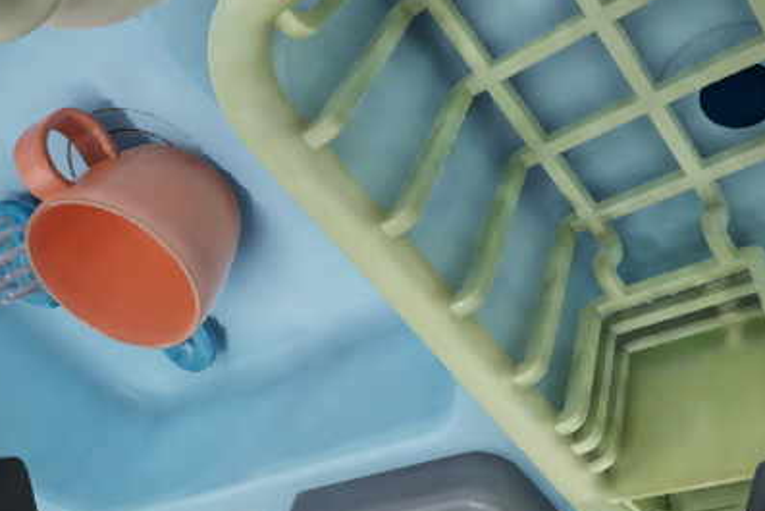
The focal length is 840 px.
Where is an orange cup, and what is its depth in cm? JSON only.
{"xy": [131, 218], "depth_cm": 22.9}
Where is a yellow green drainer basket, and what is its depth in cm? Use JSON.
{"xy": [748, 378], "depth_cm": 20.6}
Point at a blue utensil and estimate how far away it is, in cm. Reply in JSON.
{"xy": [8, 236], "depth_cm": 29.0}
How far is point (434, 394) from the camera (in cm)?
24.0
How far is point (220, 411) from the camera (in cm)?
32.0
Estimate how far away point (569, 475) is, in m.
0.208
